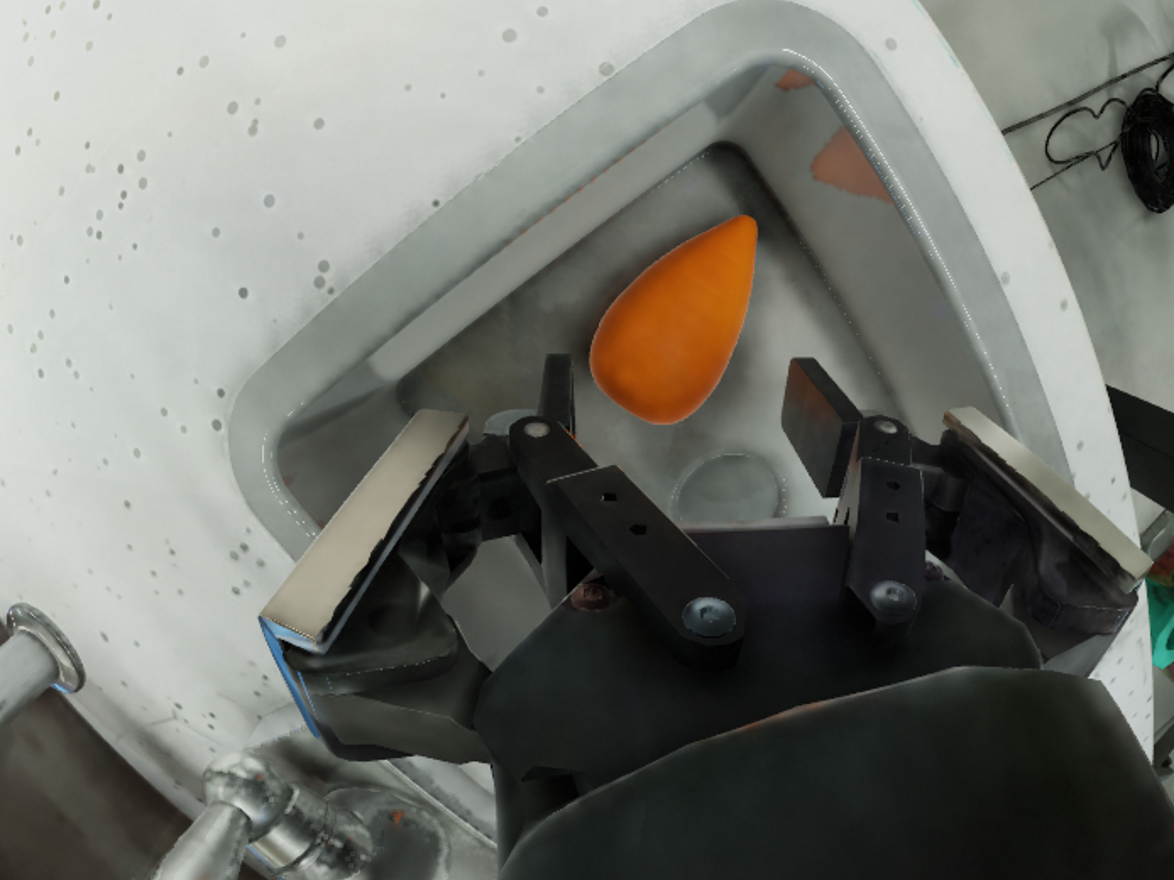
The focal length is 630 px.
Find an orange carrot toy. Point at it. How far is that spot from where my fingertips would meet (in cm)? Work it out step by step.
Where the fingertips would meet: pixel (678, 376), depth ~ 16.8 cm
Orange carrot toy: pixel (707, 283), depth ~ 16.8 cm
Ahead = object depth - fingertip depth = 16.8 - 16.8 = 0.0 cm
Right of the fingertips ~ 0.9 cm
Down from the fingertips ~ -2.6 cm
Distance = sqrt(ahead**2 + right**2 + down**2) = sqrt(0.0**2 + 0.9**2 + (-2.6)**2) = 2.8 cm
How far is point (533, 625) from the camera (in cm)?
19.7
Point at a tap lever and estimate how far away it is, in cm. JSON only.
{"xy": [244, 804], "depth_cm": 11.7}
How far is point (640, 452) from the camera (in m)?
0.206
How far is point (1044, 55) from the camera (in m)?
0.567
